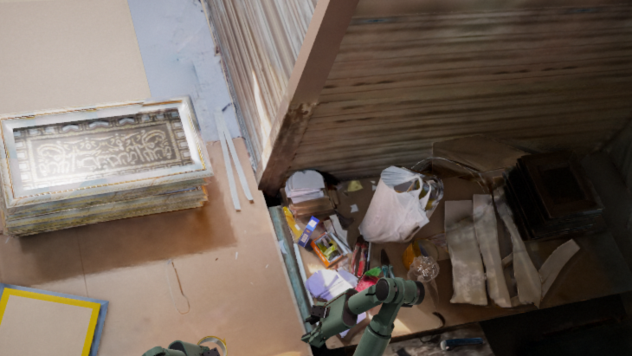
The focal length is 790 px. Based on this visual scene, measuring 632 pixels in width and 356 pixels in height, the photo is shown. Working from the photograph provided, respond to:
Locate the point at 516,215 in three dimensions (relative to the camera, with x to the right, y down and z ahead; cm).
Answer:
(66.6, 12.4, 262.9)

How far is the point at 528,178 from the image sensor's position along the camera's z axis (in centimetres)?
258.0

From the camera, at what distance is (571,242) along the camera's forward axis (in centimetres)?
263.3

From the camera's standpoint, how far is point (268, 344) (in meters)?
2.155

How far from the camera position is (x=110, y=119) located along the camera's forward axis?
2.172 meters

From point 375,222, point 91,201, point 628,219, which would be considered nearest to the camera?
point 91,201

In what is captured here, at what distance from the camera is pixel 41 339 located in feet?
6.502

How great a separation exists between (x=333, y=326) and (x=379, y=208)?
1.793ft

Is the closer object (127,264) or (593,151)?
(127,264)

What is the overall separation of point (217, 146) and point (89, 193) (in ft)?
1.716

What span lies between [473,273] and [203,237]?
2.774 feet

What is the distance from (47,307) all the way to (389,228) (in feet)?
3.241

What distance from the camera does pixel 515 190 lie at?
102.66 inches

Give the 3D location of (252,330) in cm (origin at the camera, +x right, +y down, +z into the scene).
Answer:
(-17.4, 41.7, 216.4)

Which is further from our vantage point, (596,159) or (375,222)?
(596,159)

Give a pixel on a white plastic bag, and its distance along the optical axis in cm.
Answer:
(395,222), 234.1 cm

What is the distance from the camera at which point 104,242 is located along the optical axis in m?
2.187

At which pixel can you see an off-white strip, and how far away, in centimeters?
[487,249], 251.9 centimeters

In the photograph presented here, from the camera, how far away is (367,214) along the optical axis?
241.0 cm
